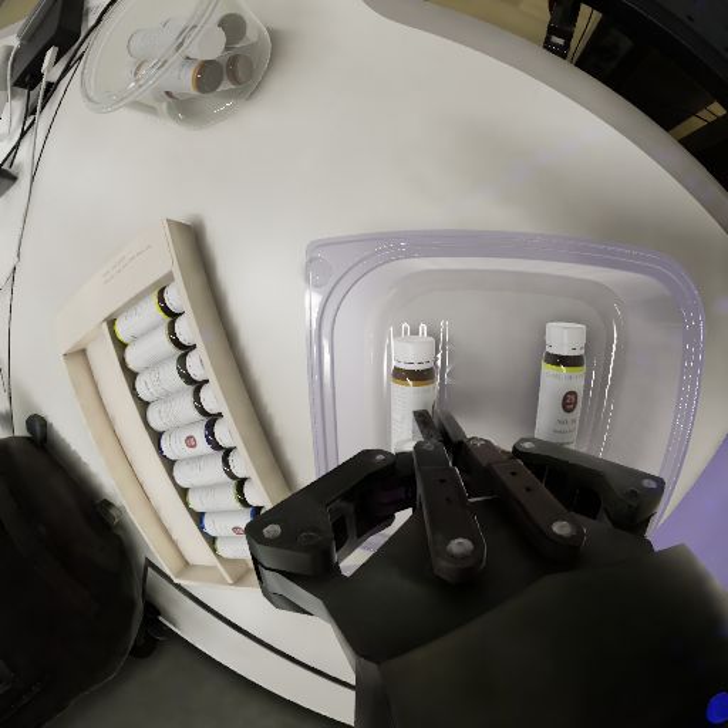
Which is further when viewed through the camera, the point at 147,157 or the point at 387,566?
the point at 147,157

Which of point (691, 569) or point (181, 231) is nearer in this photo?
point (691, 569)

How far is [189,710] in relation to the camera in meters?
0.287

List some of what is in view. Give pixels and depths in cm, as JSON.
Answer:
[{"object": "light wooden box", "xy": [97, 388], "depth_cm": 27.0}, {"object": "clear plastic container", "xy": [243, 47], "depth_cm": 14.0}]

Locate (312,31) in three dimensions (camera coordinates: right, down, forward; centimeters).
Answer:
(-3.4, -21.7, 15.9)

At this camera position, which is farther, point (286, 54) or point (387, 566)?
point (286, 54)

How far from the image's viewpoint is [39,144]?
23.5 cm

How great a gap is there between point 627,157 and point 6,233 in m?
0.651

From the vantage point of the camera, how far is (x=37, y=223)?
25.6 cm

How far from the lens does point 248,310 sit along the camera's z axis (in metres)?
0.215

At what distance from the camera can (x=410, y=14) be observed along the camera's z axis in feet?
0.473

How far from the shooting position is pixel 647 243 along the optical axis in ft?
0.486

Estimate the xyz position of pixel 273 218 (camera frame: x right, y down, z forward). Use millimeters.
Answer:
(-54, -87, 196)

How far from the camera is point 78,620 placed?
0.238 meters

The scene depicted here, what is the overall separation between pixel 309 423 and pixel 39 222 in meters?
0.382

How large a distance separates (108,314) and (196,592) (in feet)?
1.042

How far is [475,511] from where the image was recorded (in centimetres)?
9.0

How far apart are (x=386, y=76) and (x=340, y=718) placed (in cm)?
74.5
